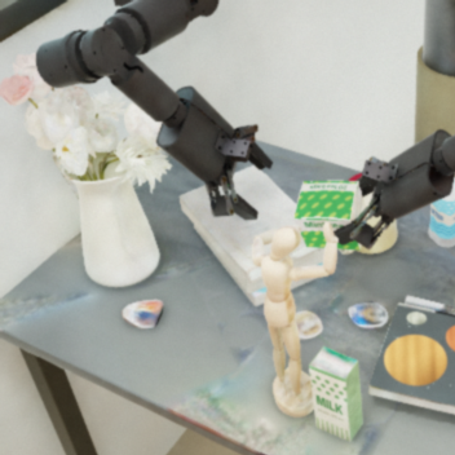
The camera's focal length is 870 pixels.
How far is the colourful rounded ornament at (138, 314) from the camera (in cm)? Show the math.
Real size ≈ 5.9 cm
Edge pixels: (123, 314), (161, 314)
Apparent size = 161 - 123 = 38 px
Distance from the camera = focal length · real size / apparent size = 870 · 5.9 / 38 = 135.1 cm
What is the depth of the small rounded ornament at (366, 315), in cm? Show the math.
Real size ≈ 5.7 cm
Edge pixels: (350, 315), (387, 315)
Apparent size = 387 - 350 = 37 px
Distance from the camera = focal length · real size / apparent size = 870 · 5.7 / 37 = 134.0 cm
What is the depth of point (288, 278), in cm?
103.7
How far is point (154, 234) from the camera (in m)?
1.494
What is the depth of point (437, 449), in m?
1.147
